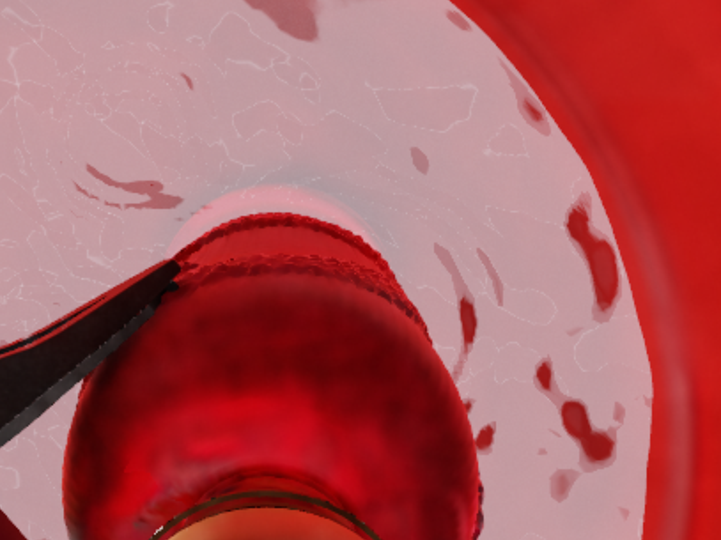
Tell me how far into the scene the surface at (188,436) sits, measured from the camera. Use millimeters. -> 216 millimetres
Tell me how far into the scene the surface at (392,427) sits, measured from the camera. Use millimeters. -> 222 millimetres
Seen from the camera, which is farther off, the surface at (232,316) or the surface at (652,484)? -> the surface at (652,484)
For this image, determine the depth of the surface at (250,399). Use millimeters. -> 217 millimetres
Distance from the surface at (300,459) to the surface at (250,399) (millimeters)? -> 13 millimetres
